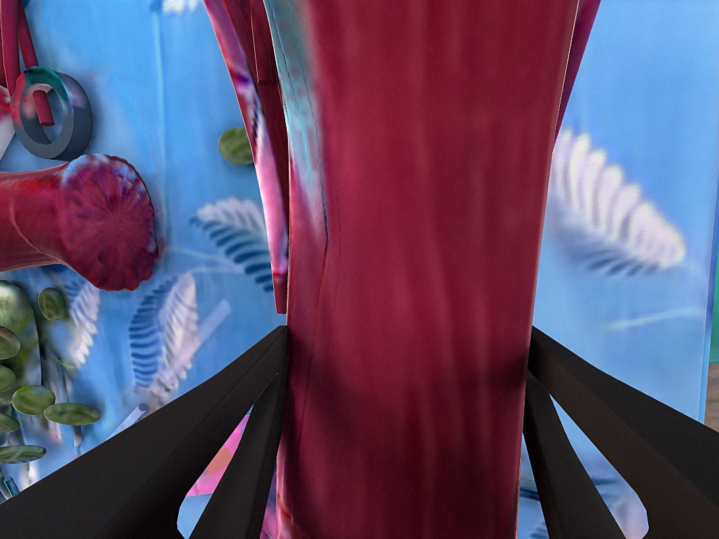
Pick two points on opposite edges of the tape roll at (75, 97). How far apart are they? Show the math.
True span ≈ 5.7 cm
Edges: (46, 159), (56, 71)
Span in pixels = √((56 − 46)² + (159 − 71)²) = 89 px
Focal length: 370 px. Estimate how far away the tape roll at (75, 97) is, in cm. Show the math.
Distance from the camera = focal length × true span ÷ span in pixels = 370 × 5.7 ÷ 89 = 23.7 cm
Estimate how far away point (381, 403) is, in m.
0.09
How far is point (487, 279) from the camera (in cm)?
8.1
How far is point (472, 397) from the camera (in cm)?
8.4
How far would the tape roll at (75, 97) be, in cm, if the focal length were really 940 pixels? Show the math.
Distance from the camera = focal length × true span ÷ span in pixels = 940 × 5.7 ÷ 89 = 60.2 cm
